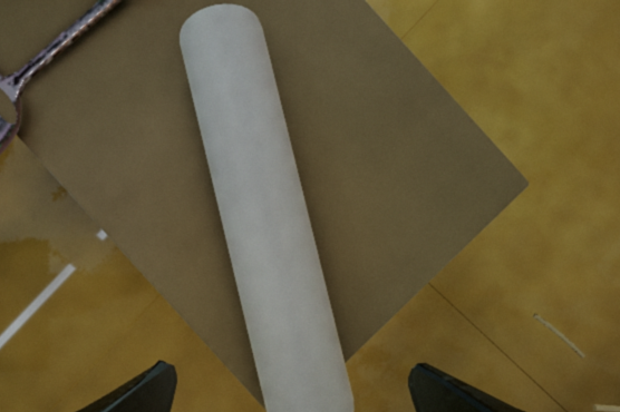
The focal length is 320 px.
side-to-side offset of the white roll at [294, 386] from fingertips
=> right by 0.6 cm
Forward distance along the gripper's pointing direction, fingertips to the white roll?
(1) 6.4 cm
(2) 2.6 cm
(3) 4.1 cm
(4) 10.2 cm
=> 3
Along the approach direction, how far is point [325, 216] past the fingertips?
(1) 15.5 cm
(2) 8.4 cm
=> 1
